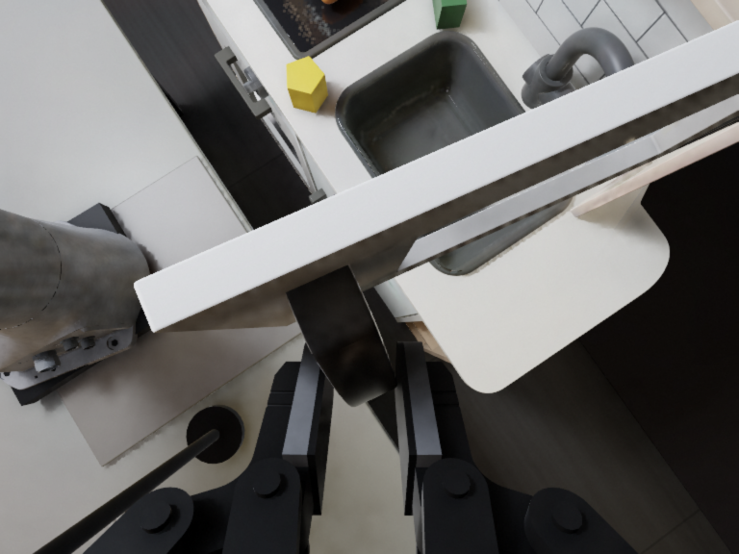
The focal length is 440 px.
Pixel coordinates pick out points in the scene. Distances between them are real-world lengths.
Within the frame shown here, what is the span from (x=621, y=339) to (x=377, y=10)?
34.77 inches

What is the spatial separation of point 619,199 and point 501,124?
47.7 centimetres

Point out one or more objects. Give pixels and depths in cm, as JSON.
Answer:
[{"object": "white door", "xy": [667, 88], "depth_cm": 7.0}, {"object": "tap spout", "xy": [573, 48], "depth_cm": 38.2}, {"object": "yellow block", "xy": [302, 93], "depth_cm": 44.2}]

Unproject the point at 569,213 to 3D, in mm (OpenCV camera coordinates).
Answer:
(214, -69, 470)

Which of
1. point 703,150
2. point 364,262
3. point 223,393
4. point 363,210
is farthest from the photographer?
point 223,393

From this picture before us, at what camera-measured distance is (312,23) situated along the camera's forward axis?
0.49 m

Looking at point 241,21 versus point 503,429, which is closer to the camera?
point 241,21

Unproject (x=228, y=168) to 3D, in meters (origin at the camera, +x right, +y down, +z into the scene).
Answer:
(-0.335, -0.258, 1.043)

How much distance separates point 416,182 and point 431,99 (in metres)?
0.53

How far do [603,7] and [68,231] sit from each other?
56.1cm

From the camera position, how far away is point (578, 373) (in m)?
1.00

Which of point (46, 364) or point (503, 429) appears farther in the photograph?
point (503, 429)

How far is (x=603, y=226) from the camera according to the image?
1.537 ft

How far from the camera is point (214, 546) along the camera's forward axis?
0.253 feet

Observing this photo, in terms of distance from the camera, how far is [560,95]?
44.1 cm

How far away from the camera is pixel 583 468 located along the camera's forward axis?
978mm

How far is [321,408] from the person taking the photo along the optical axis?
0.10 m

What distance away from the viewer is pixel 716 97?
8.6 cm
